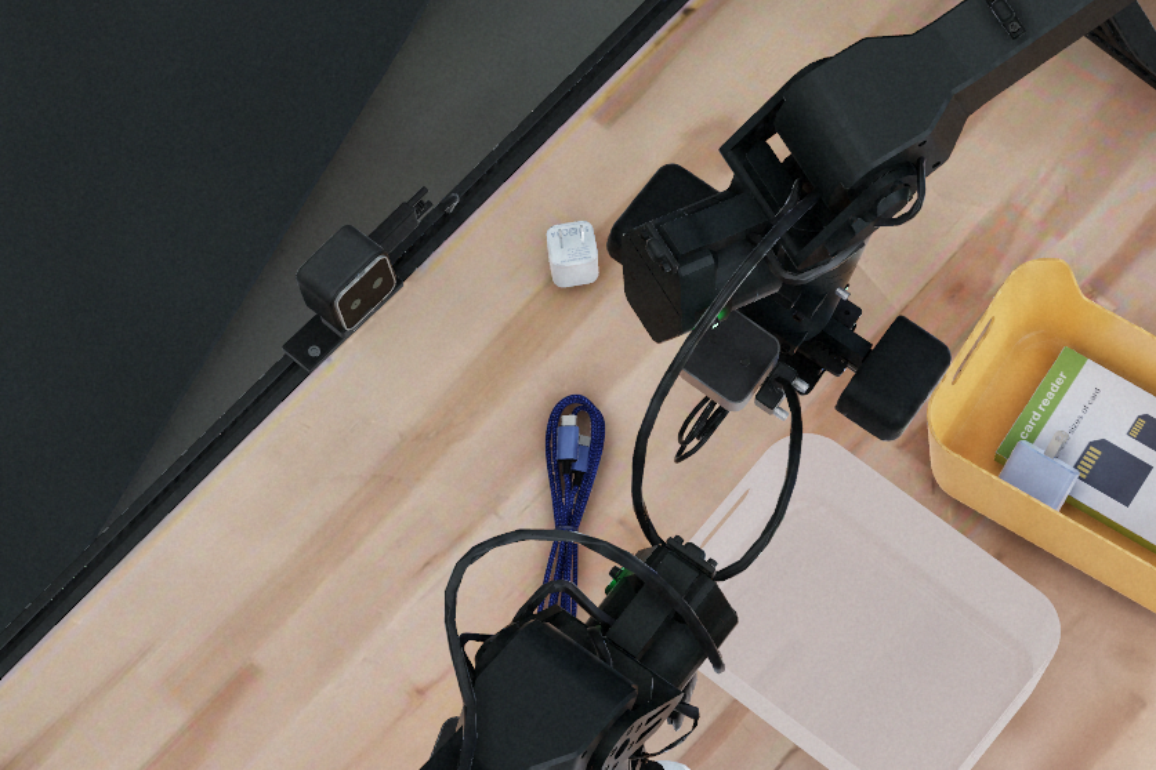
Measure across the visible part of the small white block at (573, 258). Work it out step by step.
True size ≈ 4.0 cm
Opposite edges: (567, 222), (578, 285)
Size in the image = √((578 - 567)² + (285 - 222)²) = 64 px
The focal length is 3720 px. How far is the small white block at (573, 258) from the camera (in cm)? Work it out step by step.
Distance from the camera = focal length × true size / size in the image = 3720 × 4.0 / 64 = 232.5 cm
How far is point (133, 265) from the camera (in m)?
3.112
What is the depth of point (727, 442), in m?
2.157
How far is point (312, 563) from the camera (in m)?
2.125
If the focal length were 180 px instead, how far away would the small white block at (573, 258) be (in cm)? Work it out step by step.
Distance from the camera = focal length × true size / size in the image = 180 × 4.0 / 64 = 11.2 cm
